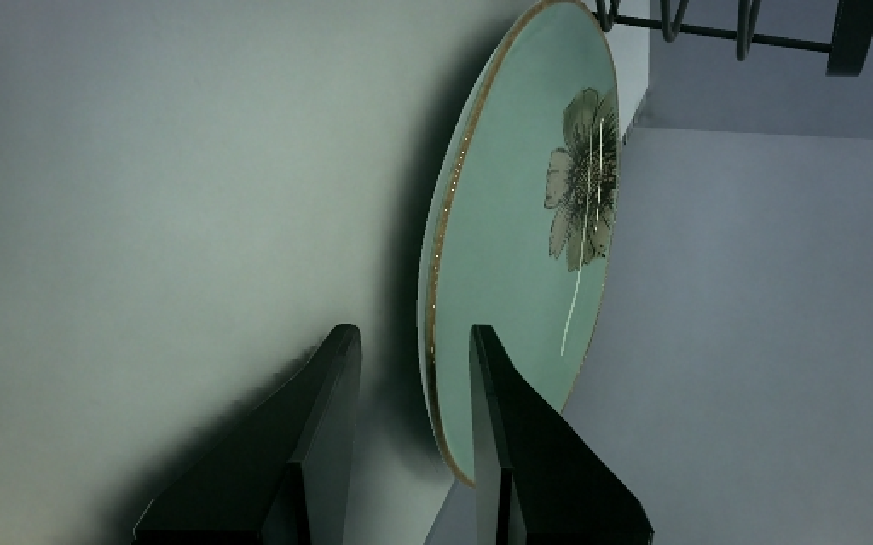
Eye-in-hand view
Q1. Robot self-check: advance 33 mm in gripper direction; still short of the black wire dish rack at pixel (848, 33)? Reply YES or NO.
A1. YES.

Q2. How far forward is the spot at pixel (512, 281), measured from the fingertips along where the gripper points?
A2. Estimated 81 mm.

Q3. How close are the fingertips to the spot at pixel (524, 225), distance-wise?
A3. 102 mm.

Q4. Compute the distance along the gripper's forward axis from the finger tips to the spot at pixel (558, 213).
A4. The spot at pixel (558, 213) is 127 mm ahead.

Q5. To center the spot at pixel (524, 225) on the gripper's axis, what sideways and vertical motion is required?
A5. Go 44 mm right and 17 mm up.

